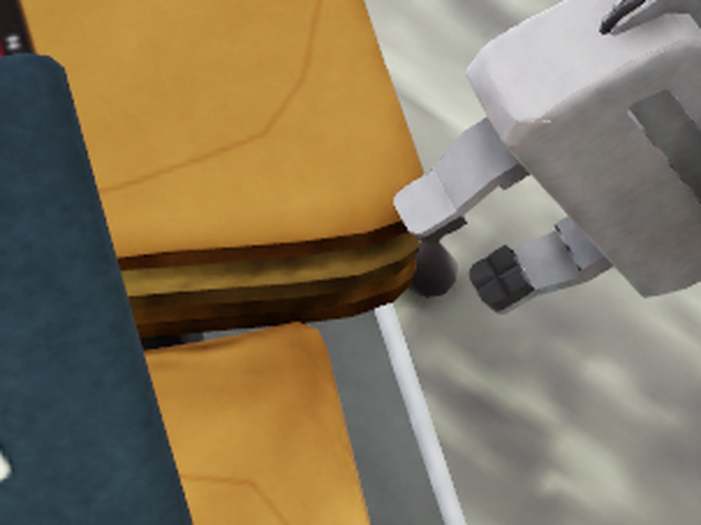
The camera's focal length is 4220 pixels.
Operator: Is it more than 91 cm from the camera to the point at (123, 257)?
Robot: yes
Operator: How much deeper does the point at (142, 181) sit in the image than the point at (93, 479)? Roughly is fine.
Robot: The difference in camera distance, the point at (142, 181) minus the point at (93, 479), is 29 cm.
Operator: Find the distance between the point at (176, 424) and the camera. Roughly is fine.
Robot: From the lens, the point at (176, 424) is about 149 cm away.
